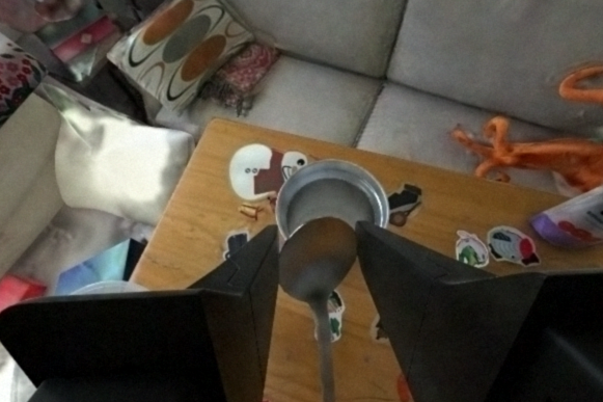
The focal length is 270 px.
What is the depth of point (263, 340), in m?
0.074
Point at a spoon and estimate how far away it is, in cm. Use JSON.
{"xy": [306, 260], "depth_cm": 11.5}
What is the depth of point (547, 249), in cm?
33.0
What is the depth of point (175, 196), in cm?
38.4
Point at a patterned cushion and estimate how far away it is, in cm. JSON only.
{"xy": [197, 39], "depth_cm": 101.5}
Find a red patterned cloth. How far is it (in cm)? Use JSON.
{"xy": [259, 53], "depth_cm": 113.8}
